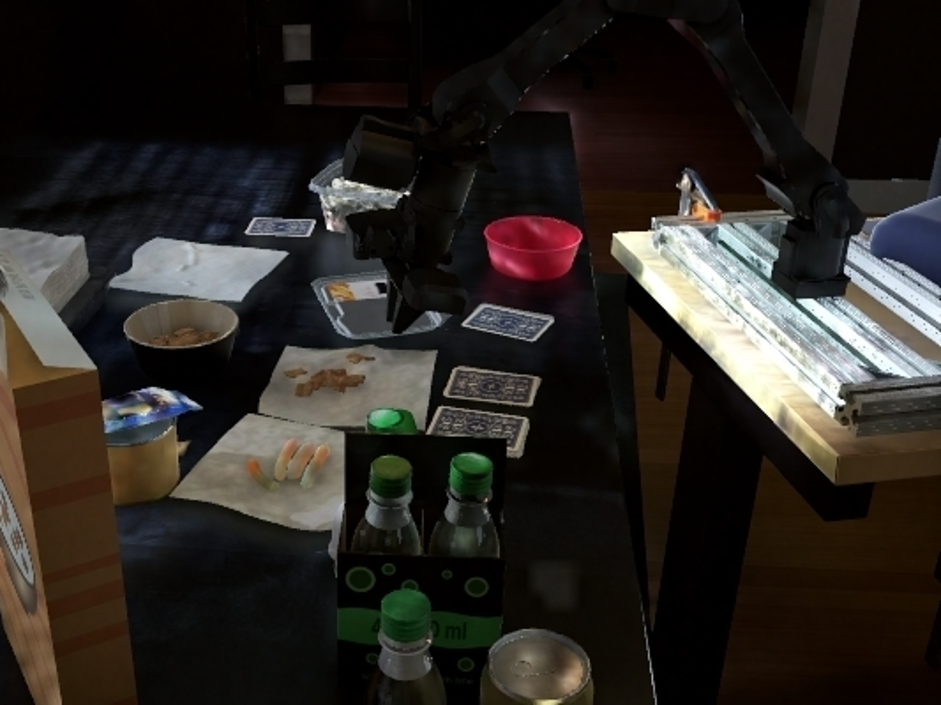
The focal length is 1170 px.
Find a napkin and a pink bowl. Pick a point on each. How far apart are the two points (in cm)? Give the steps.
Napkin: at (406, 380), depth ≈ 119.7 cm
Pink bowl: at (514, 242), depth ≈ 150.8 cm
Difference across the image ≈ 22.4 cm
Depth difference = 150.8 − 119.7 = 31.1 cm
Distance = √(difference across the image² + depth difference²) = √(22.4² + 31.1²) = 38.3 cm
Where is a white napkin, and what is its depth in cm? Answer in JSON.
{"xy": [242, 272], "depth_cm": 145.3}
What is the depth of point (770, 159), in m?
1.265
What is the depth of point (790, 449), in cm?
120.2
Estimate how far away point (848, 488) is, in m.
1.131
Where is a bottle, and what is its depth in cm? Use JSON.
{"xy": [410, 628], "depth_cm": 62.1}
